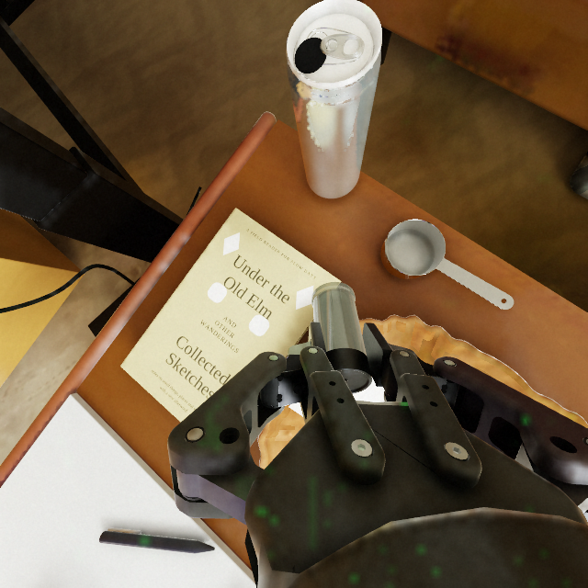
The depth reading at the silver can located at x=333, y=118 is seventeen centimetres.
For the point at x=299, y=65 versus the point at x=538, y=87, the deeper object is the point at x=538, y=87.
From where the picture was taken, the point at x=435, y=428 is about eight centimetres away.
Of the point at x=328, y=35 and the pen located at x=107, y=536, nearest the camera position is the point at x=328, y=35.
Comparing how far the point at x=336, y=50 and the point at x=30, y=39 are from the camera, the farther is the point at x=30, y=39.
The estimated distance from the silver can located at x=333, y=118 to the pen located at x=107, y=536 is forty-four centimetres.
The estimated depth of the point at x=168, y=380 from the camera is twenty-seven centimetres.
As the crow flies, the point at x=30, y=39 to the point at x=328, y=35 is one hundred fifty-one centimetres.
